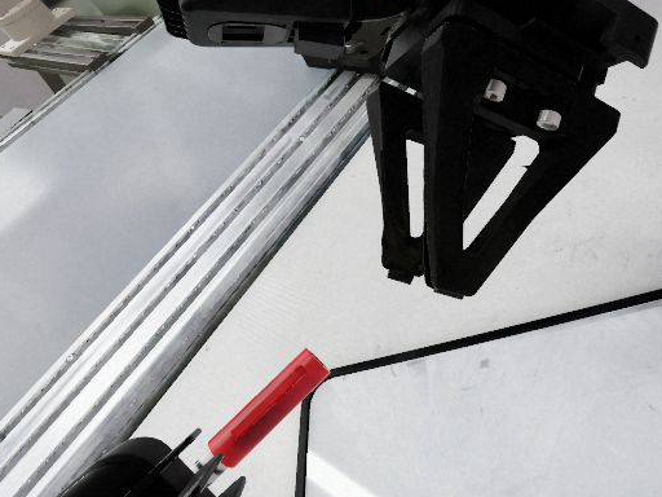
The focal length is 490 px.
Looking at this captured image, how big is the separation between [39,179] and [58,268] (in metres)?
0.194

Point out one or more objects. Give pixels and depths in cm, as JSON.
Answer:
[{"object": "red marker cap", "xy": [309, 369], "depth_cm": 17.0}]

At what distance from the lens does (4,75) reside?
1242mm

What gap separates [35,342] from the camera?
1.564 ft

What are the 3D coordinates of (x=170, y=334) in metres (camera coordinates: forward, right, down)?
(0.406, -0.112, 0.064)

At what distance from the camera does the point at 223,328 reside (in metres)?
0.403

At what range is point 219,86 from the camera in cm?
63.1

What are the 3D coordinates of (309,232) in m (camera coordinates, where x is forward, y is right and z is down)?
(0.423, -0.011, -0.014)

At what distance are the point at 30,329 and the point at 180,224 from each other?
14.9 cm

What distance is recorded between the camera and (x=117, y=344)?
0.434m

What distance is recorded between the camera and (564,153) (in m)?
0.143

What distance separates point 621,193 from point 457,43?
9.47 inches

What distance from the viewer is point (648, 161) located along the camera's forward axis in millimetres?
305

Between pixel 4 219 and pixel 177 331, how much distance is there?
35.3cm

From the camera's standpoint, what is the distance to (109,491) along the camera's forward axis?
7.5 centimetres
